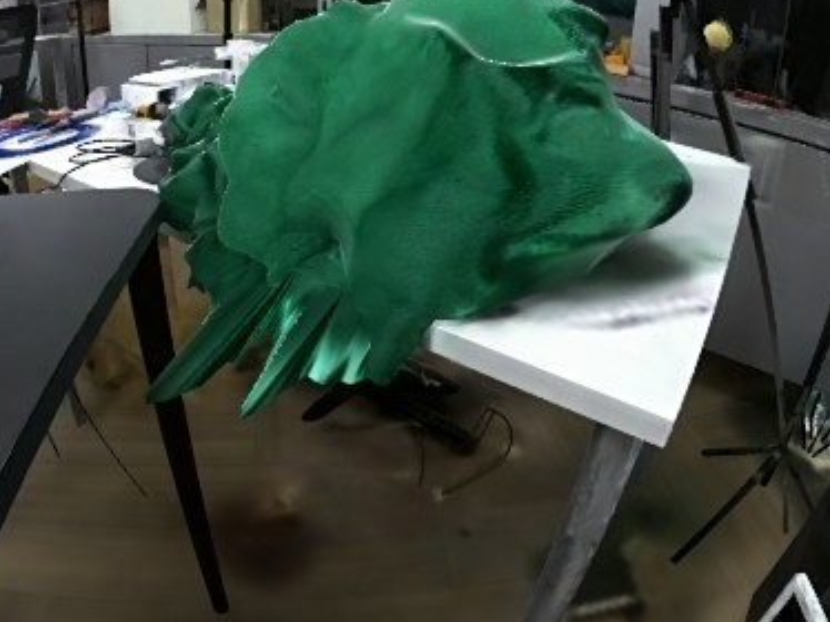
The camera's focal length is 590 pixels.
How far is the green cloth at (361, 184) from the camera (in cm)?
43.3
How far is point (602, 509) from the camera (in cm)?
39.4
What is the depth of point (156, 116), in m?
0.91
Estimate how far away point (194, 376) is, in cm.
42.8
